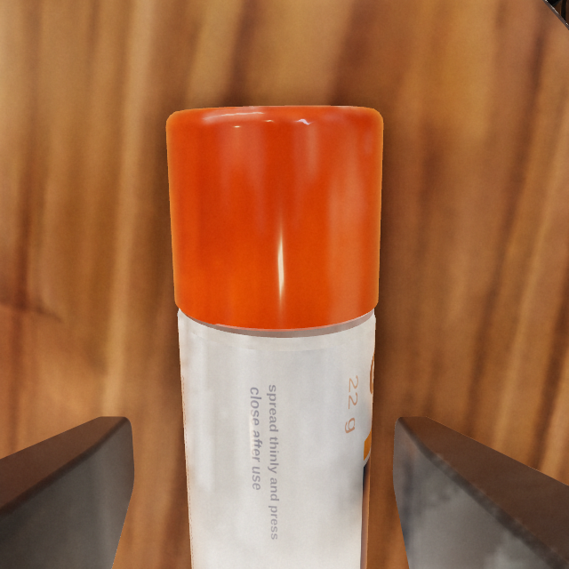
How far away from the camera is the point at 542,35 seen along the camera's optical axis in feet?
0.248

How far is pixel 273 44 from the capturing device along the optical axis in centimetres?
8.1

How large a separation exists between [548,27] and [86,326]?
0.266 ft

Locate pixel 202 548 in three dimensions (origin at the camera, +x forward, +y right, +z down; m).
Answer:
(0.076, -0.011, 0.034)

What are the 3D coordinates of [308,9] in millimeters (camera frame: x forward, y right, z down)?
(79, 3, -37)

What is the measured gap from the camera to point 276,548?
0.227ft

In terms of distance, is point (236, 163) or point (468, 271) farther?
point (468, 271)

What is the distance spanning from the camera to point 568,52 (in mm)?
76

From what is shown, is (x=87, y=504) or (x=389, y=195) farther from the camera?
(x=389, y=195)

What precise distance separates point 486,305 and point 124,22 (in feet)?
0.219

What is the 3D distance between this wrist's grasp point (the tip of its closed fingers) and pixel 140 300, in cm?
3.2

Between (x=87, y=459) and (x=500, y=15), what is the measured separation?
0.074m

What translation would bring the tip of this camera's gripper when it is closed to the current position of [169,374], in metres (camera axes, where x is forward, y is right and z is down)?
(0.015, -0.016, -0.009)

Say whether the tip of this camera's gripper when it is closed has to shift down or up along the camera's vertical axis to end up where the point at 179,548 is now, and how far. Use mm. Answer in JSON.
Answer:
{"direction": "down", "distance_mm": 24}

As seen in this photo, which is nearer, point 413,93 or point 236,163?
point 236,163

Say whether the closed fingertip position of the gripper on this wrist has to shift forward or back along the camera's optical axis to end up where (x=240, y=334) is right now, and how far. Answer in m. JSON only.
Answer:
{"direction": "back", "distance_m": 0.017}

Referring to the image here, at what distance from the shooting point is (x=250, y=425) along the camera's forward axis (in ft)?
0.216

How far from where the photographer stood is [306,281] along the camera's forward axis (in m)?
0.061

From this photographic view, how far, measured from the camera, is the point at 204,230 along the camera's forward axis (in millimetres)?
62

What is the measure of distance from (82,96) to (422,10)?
5.0 cm

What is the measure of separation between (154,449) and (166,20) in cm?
6.9

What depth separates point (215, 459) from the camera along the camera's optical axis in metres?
0.069

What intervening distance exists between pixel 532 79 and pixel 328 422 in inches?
2.06

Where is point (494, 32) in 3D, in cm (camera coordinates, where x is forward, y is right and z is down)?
(7.6, 2.8, -3.3)

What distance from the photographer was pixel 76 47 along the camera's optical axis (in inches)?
3.35
